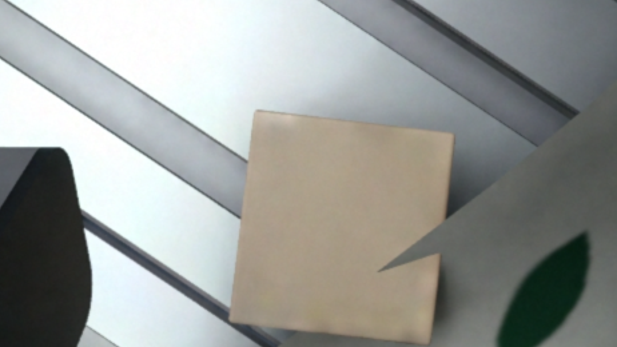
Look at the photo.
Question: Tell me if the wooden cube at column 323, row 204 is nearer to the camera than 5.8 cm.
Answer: no

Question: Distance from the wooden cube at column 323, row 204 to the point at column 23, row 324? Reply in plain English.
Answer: That's roughly 5.4 cm.

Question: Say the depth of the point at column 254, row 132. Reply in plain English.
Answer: Roughly 13.2 cm.

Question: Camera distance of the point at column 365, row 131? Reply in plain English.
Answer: 13.1 cm or so.

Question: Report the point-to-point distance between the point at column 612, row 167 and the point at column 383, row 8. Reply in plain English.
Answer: I'd say 6.0 cm.

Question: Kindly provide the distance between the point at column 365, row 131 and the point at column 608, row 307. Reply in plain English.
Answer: Around 5.1 cm.

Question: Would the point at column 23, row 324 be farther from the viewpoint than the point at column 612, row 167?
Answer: no

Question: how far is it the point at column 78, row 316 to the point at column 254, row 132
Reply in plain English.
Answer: They're about 4.1 cm apart.

